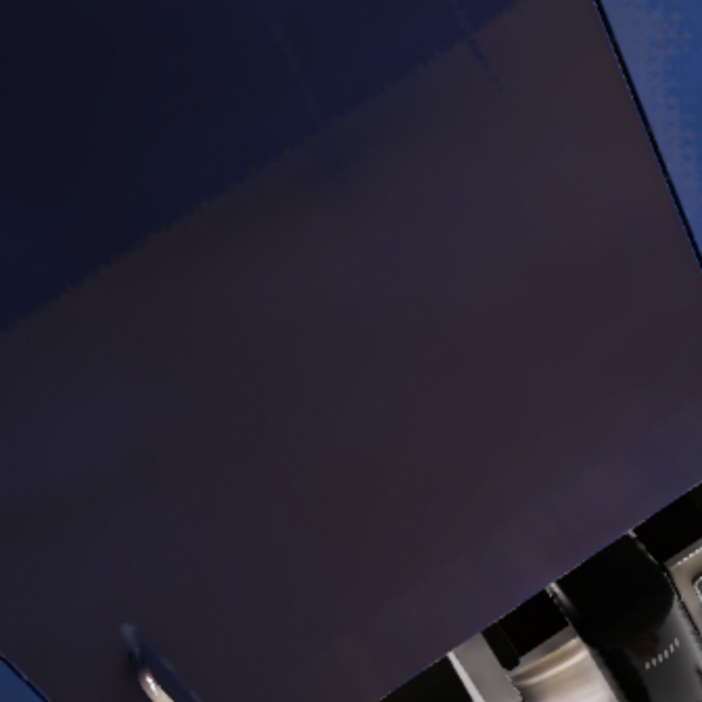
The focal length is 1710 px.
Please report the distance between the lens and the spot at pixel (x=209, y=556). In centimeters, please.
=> 94.1 cm
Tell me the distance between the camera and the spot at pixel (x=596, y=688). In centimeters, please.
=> 132.1 cm
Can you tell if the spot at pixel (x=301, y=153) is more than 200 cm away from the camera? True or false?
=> False
